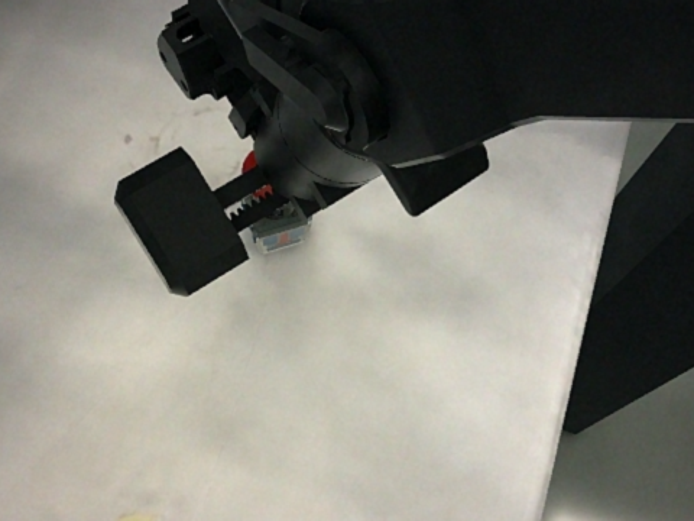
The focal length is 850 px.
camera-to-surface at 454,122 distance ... 0.22m
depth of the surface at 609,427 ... 1.35m
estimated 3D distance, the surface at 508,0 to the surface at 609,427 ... 1.27m
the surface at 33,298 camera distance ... 0.54m
